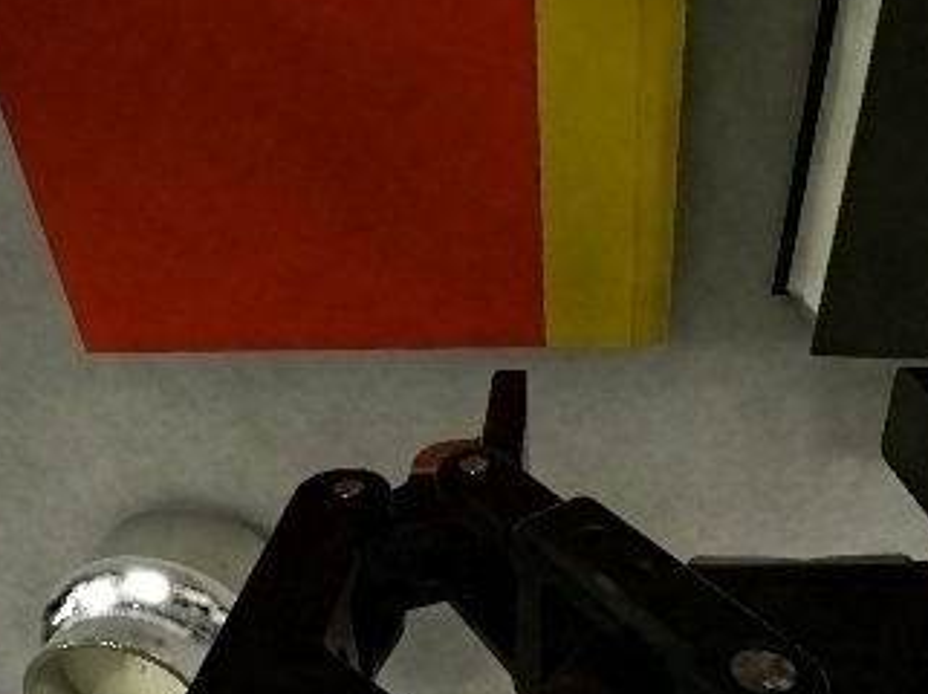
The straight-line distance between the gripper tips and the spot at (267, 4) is 129 millimeters.
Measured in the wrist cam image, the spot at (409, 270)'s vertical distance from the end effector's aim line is 17 millimeters up.
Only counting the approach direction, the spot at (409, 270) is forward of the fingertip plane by 36 millimeters.
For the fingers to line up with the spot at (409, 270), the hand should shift 71 millimeters to the left.
